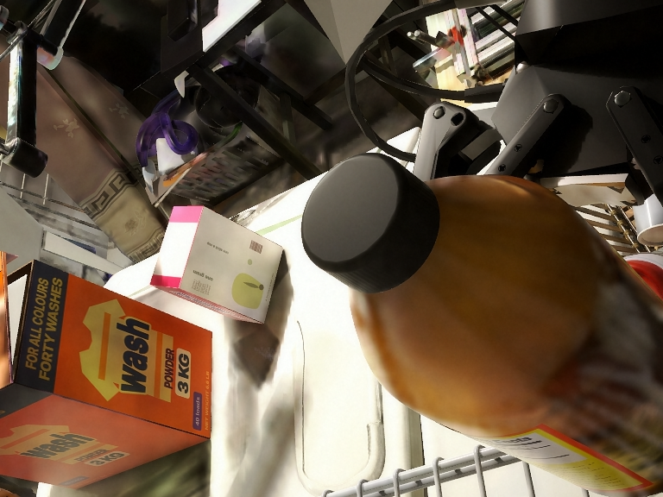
<question>Determine whether pixel [406, 92] is located at a distance greater than 4500 millimetres from the camera. Return JSON.</question>
<answer>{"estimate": false}</answer>
<question>how far behind pixel [441, 325], depth-wise, is pixel [17, 129]? (Unit: mm) Return JSON.</question>
<answer>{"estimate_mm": 691}</answer>
<question>Pixel [154, 318] — depth? (Unit: mm) Return JSON.</question>
<answer>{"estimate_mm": 993}</answer>
